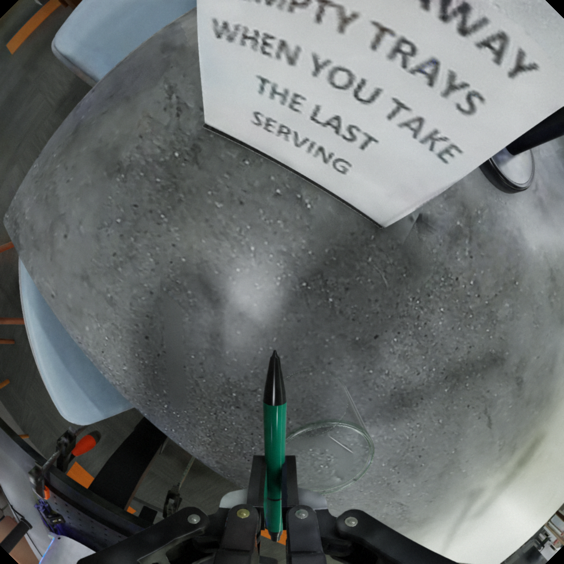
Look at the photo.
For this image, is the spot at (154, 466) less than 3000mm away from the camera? yes
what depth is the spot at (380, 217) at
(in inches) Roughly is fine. Looks like 9in.
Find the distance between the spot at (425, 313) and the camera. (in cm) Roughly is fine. 24cm.
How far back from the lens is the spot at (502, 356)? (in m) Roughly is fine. 0.25m or so.
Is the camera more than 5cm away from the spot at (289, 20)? yes
